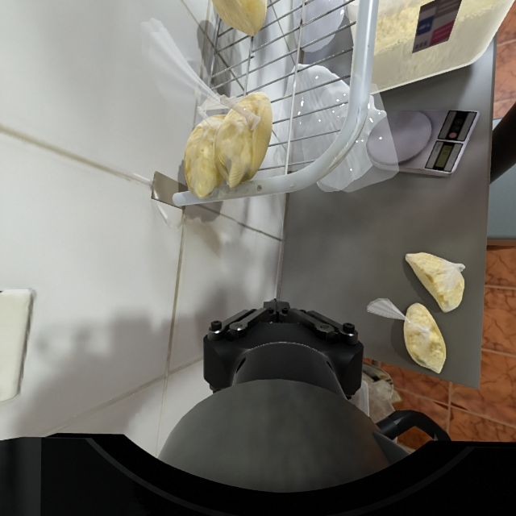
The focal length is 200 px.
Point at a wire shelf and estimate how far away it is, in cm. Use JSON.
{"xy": [312, 173], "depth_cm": 23.8}
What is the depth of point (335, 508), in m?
0.012
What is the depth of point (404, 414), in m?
0.074
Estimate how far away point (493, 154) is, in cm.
70.5
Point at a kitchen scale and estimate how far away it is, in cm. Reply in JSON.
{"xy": [425, 151], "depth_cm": 53.5}
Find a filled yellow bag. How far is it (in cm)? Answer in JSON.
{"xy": [247, 134], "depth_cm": 24.9}
